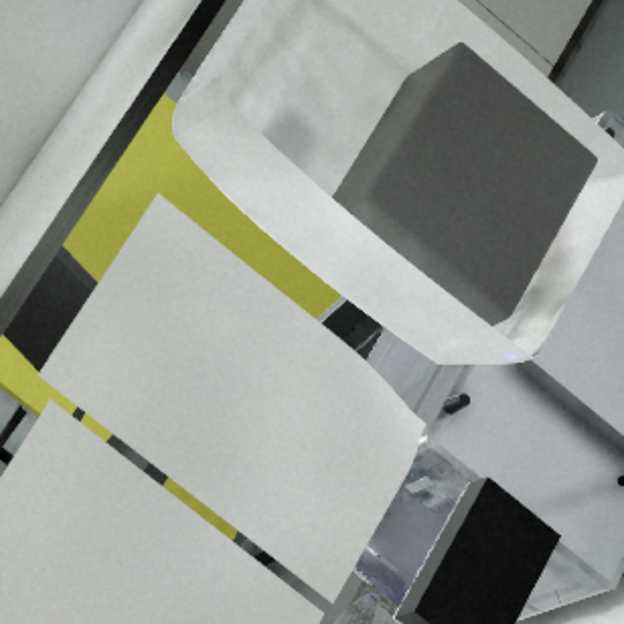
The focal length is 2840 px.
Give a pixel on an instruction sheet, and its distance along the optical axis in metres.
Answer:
[268,426], 2.363 metres

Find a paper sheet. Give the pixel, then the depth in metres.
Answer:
(173, 598), 2.277 metres

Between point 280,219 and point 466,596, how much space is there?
0.386m

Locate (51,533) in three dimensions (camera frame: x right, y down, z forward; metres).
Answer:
(-0.206, 0.176, 2.239)

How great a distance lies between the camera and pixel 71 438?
2270 millimetres

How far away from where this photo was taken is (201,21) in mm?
2436

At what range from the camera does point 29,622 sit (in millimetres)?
2210

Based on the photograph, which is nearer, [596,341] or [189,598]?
[189,598]

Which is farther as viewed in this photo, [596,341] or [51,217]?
[596,341]

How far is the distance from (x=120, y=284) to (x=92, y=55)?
42.4 centimetres

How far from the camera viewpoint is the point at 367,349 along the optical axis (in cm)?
318.4

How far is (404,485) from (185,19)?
518 mm

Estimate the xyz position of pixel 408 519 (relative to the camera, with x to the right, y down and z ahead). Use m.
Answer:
(0.092, 0.199, 2.725)

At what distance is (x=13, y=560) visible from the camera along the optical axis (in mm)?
2217

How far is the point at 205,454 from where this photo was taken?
2.326 m

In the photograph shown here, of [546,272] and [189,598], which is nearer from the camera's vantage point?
[189,598]

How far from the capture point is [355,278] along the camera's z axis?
8.335ft

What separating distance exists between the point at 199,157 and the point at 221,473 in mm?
330

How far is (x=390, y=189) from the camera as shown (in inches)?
98.08

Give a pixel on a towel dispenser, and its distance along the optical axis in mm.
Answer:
(325, 94), 2645 mm
